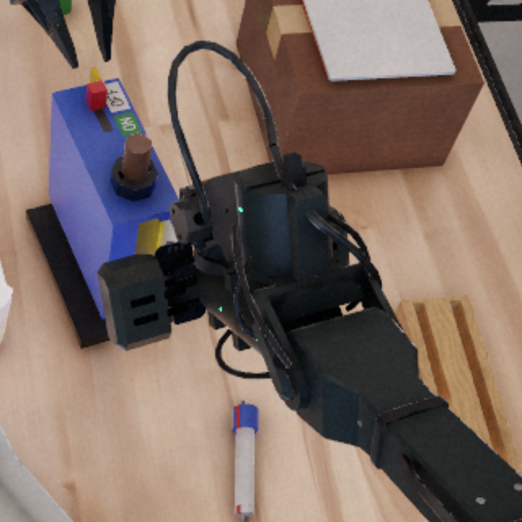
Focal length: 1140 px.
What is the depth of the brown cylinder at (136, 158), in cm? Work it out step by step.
True span ≈ 3.7 cm
Edges: (134, 181), (139, 134)
Span in the image = √((139 - 134)² + (181 - 134)²) = 47 px
Depth = focal length · true span / span in the image = 1140 · 3.7 / 47 = 89.7 cm
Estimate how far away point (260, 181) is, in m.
0.687
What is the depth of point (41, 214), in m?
1.059
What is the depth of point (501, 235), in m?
1.151
